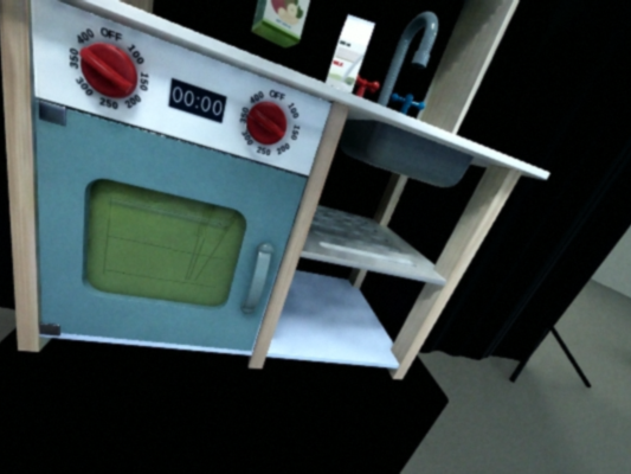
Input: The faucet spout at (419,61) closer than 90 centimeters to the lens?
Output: yep
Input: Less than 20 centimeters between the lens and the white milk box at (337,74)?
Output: nope
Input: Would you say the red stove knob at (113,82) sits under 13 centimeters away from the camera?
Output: nope
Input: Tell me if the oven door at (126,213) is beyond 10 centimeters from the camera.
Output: yep
